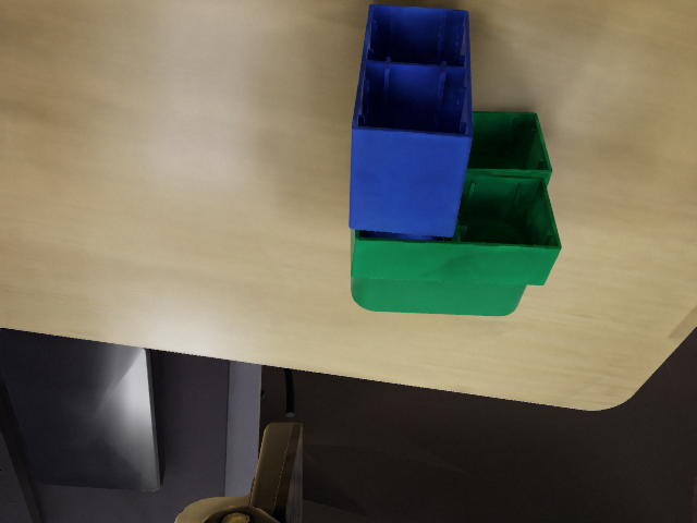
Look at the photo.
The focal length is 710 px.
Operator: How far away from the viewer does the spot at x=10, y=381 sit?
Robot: The camera is 46.4 cm from the spot at x=10, y=381.
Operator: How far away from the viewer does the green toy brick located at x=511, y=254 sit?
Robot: The camera is 21.6 cm from the green toy brick located at x=511, y=254.
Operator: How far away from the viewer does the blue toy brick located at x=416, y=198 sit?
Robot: The camera is 19.8 cm from the blue toy brick located at x=416, y=198.
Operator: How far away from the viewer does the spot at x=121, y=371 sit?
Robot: The camera is 45.6 cm from the spot at x=121, y=371.
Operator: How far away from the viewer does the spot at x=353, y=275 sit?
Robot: The camera is 22.4 cm from the spot at x=353, y=275.
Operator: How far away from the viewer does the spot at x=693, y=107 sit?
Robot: The camera is 25.4 cm from the spot at x=693, y=107.
